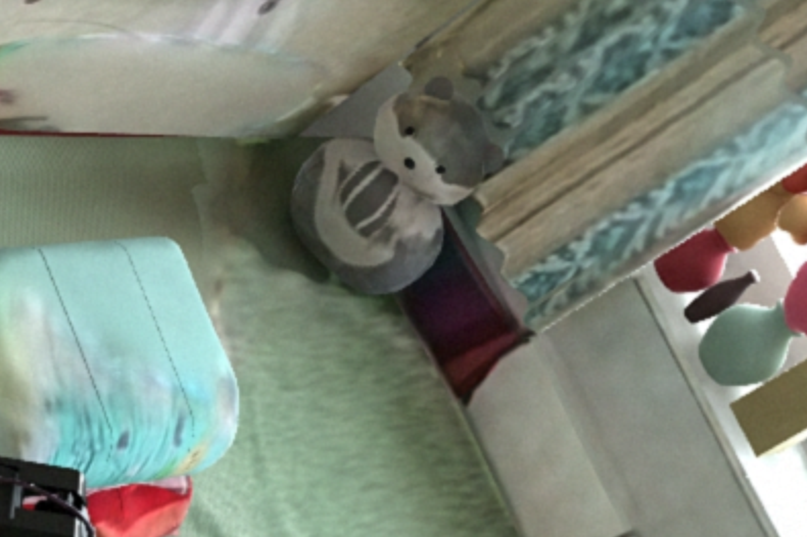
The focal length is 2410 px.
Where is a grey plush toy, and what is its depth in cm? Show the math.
Pixel: (368, 231)
Edge pixels: (320, 261), (473, 108)
Size in pixels = √((473 - 320)² + (261 - 108)²) = 216 px
Real size ≈ 33.1 cm
Depth = focal length · real size / size in pixels = 2410 · 33.1 / 216 = 369.3 cm
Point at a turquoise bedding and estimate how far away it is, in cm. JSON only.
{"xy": [129, 370], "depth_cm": 293.3}
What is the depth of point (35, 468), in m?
2.550
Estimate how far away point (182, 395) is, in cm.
300.0
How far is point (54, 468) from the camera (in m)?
2.555
